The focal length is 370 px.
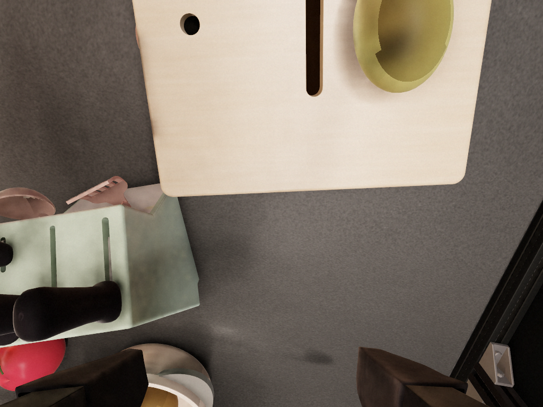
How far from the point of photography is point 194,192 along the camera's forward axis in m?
0.179

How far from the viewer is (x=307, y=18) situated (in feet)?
0.783

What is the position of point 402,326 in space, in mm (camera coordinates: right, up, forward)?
(124, -116, 347)

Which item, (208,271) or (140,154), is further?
(208,271)

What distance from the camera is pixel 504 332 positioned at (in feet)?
1.096

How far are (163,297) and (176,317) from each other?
0.123 metres

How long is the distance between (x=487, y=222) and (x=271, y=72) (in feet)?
0.813

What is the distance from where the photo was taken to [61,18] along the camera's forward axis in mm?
248

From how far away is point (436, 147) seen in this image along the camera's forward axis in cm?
17.5

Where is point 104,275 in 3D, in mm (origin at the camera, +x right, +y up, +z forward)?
(-83, -36, 182)

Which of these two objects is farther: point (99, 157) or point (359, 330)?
point (359, 330)

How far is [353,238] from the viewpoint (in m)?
0.313

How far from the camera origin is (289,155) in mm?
174

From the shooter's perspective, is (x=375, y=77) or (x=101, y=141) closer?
(x=375, y=77)

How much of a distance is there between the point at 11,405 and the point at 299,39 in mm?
152

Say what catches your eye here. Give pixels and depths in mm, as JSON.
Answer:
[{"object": "toy turner", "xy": [113, 194], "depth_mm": 215}]

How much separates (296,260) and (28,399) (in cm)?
25.4

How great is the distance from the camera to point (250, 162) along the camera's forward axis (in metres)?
0.175
